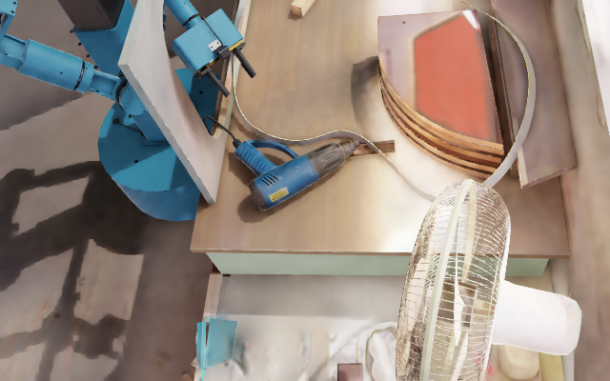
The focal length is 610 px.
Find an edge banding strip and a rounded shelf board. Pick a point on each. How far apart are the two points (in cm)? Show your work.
Edge banding strip: at (392, 166), depth ≈ 138.1 cm
Rounded shelf board: at (462, 98), depth ≈ 130.8 cm
Difference across the image ≈ 20.1 cm
Depth difference = 138.1 − 130.8 = 7.3 cm
Distance = √(difference across the image² + depth difference²) = √(20.1² + 7.3²) = 21.4 cm
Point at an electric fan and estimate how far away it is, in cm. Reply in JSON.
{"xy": [454, 351], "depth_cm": 106.5}
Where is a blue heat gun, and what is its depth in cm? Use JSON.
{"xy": [283, 183], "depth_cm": 133.9}
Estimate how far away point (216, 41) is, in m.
1.38
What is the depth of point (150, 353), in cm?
212.3
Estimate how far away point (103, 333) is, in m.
2.19
